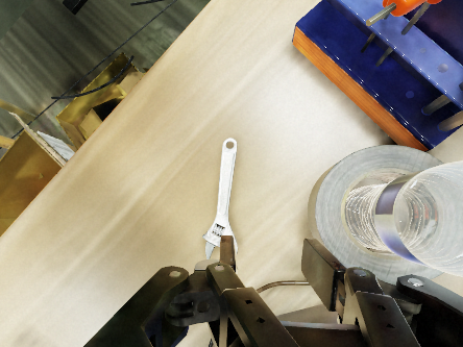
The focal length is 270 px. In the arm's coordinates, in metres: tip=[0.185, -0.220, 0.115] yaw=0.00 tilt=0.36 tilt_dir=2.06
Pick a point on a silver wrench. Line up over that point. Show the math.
Silver wrench: pixel (213, 241)
Spot straight below the gripper: (264, 232)
Offset right in the image ≈ -0.059 m
Offset up in the image ≈ -0.011 m
Image right, in the arm's axes = (cos(yaw), sin(yaw)) = (cos(0.00), sin(0.00)) = (1.000, 0.000)
Image up, in the arm's axes = (-sin(yaw), cos(yaw)) = (0.000, 1.000)
Move = offset right × image right + offset up × image up = -0.059 × (1.000, 0.000) + (-0.011) × (0.000, 1.000) = (-0.059, -0.011) m
Target = tip + move = (0.185, -0.220) + (-0.059, -0.011) = (0.126, -0.231) m
Distance to move = √((-0.059)² + (-0.011)²) = 0.060 m
Lined up to begin with (within 0.02 m)? 0.060 ≥ 0.02, so no
